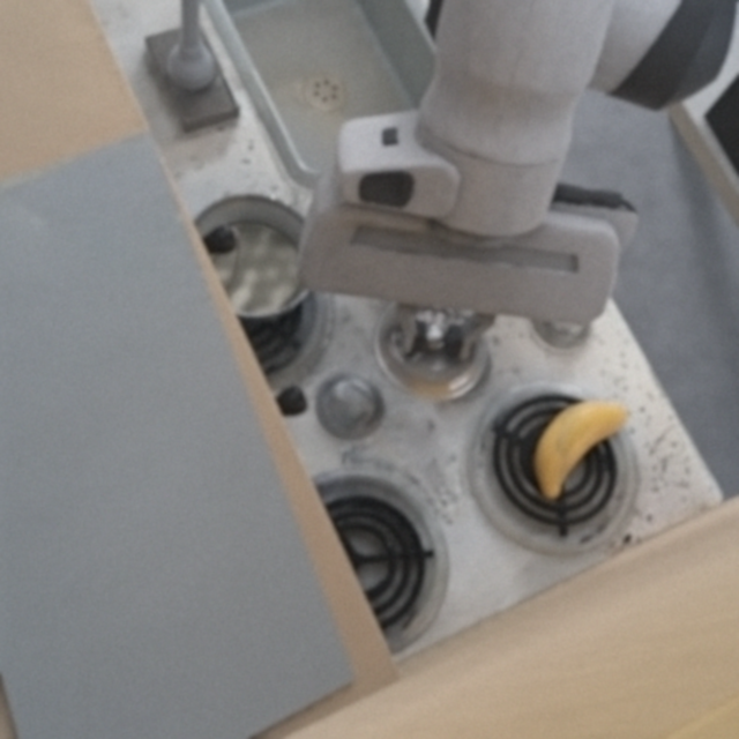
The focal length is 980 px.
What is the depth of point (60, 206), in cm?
48.4
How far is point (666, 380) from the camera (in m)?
1.57
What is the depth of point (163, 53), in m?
0.76
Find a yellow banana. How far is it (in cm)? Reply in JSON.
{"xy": [558, 460], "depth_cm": 67.3}
